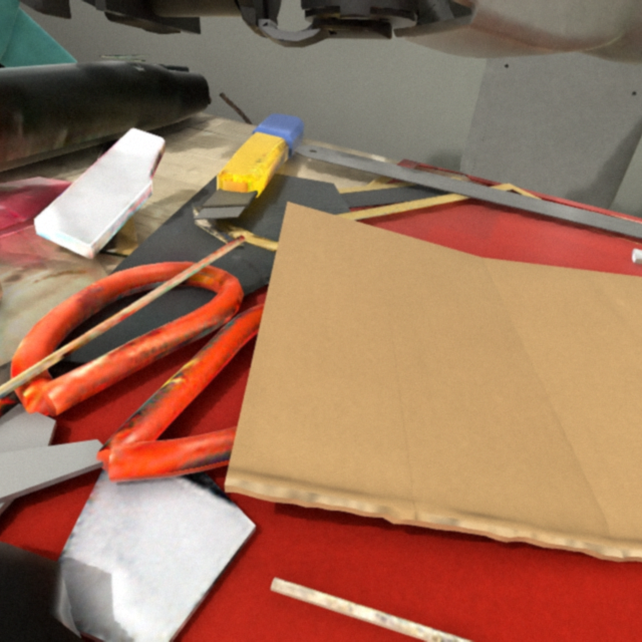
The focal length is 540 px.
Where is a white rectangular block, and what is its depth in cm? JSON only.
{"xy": [65, 219], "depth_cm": 22.6}
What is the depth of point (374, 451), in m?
0.141
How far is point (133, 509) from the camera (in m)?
0.130
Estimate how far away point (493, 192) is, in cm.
35.9
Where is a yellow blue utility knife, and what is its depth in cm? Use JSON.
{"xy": [256, 157], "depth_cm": 30.8}
